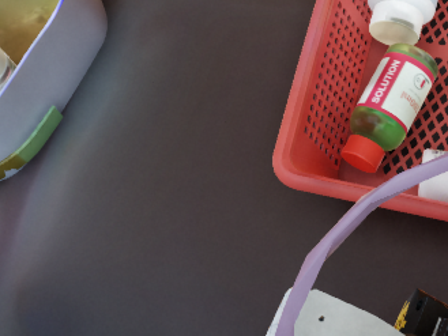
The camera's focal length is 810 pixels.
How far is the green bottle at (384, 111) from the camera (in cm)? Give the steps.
Real size ≈ 9.5 cm
Edges: (356, 167), (419, 47)
Apparent size = √((419 - 356)² + (167 - 47)²) = 136 px
Distance = focal length × real size / apparent size = 810 × 9.5 / 136 = 56.6 cm
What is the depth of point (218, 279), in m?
0.554
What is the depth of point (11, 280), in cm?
56.4
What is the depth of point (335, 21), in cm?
56.5
